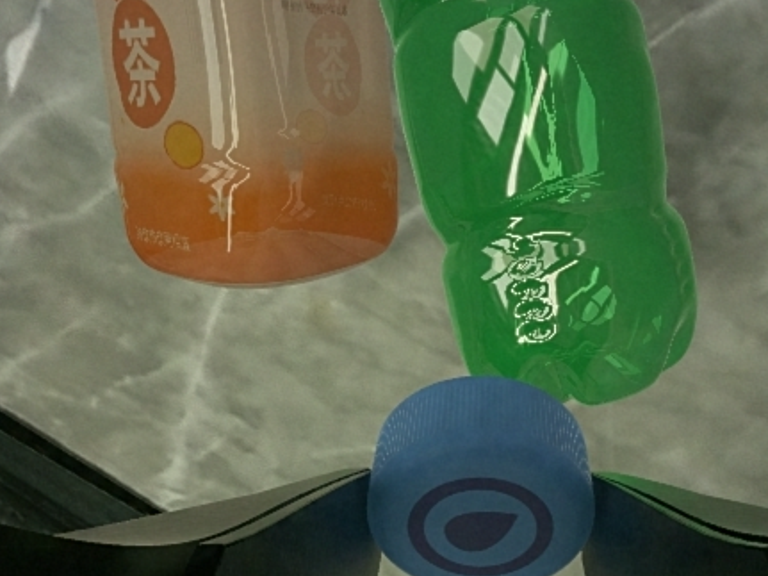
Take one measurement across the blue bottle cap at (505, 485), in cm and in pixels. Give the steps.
Physical size: about 3.0 cm
Opposite edges: (368, 485), (591, 485)
Apparent size = 591 - 368 = 223 px
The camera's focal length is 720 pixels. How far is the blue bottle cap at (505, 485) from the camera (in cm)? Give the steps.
Distance from the camera = focal length * physical size / apparent size = 720 * 3.0 / 223 = 9.7 cm
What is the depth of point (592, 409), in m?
0.23
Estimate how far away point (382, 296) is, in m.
0.22
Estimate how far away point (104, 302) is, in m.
0.23
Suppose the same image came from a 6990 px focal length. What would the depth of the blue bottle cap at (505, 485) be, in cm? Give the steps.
Distance from the camera = focal length * physical size / apparent size = 6990 * 3.0 / 223 = 94.0 cm
